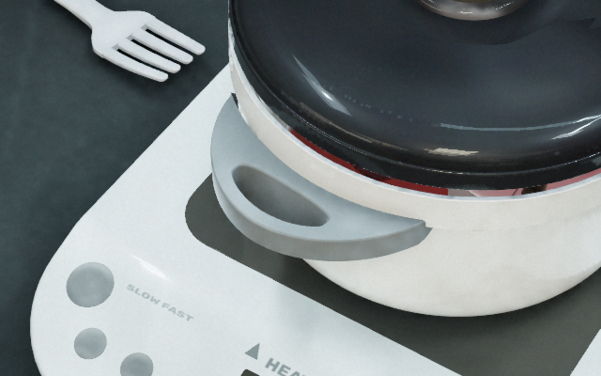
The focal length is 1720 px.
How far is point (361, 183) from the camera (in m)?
0.394
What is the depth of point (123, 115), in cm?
53.3
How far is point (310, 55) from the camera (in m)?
0.398
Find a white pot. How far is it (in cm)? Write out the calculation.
Location: (493, 242)
Opposite edges: (214, 125), (586, 278)
Size in the image = √((586 − 214)² + (278 − 125)²) = 402 px
Actual size ≈ 10.0 cm
Distance from the camera = focal length × actual size / size in the image = 1720 × 10.0 / 402 = 42.8 cm
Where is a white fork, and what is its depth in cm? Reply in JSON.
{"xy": [100, 23], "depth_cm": 55.4}
